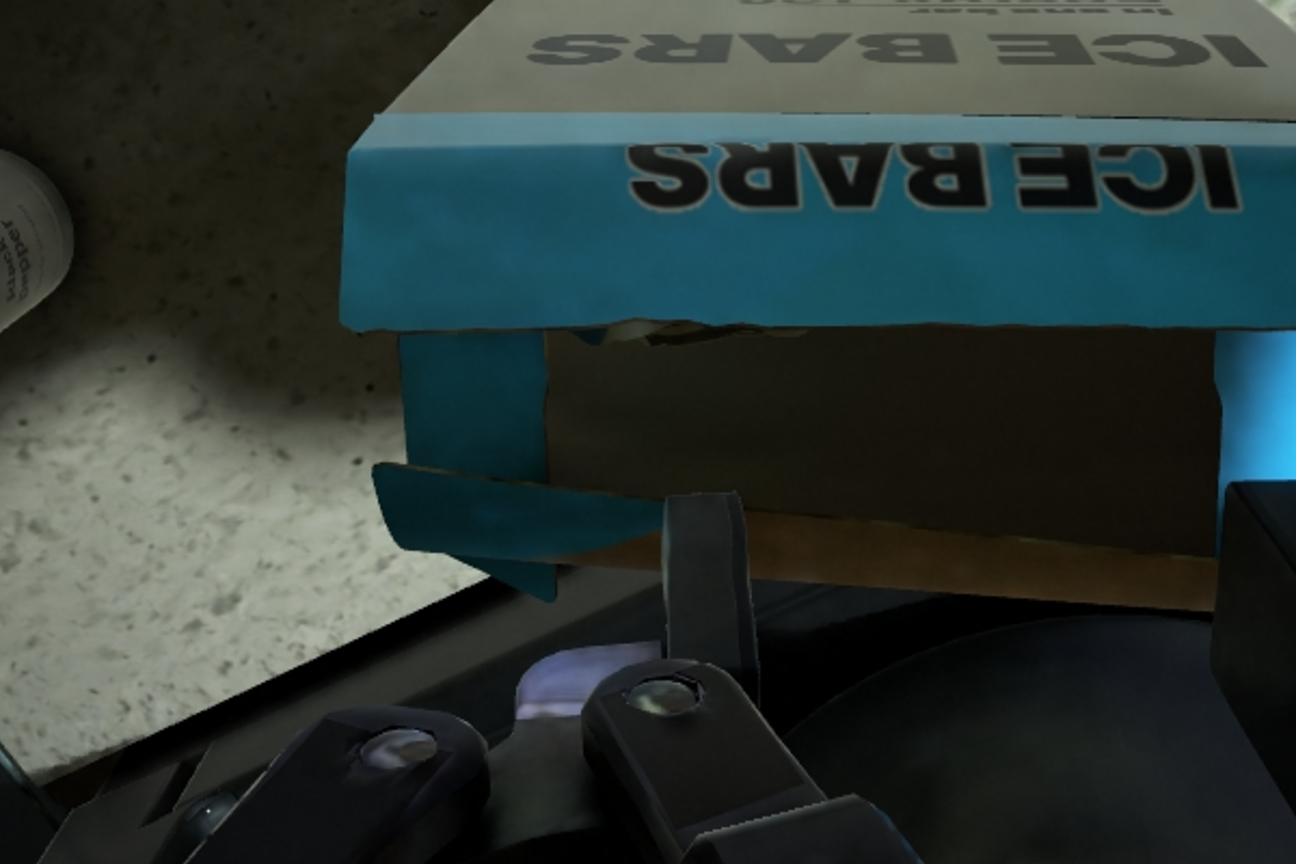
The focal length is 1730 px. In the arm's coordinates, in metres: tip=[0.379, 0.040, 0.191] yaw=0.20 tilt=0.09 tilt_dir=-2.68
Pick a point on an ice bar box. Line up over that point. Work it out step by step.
Ice bar box: pixel (1115, 333)
Spot straight below the gripper: (882, 77)
Offset right in the picture ≈ 0.045 m
Offset up in the picture ≈ -0.036 m
Picture right, in the arm's axes = (cos(yaw), sin(yaw)) = (cos(0.20), sin(0.20)) = (0.980, 0.199)
Picture up, in the arm's axes = (-sin(yaw), cos(yaw)) = (-0.199, 0.980)
Move = offset right × picture right + offset up × picture up = 0.045 × (0.980, 0.199) + (-0.036) × (-0.199, 0.980) = (0.051, -0.026) m
New position = tip + move = (0.379, 0.040) + (0.051, -0.026) = (0.430, 0.014) m
Distance to move = √(0.051² + (-0.026)²) = 0.057 m
Lined up before the move (within 0.02 m)? 0.057 ≥ 0.02, so no
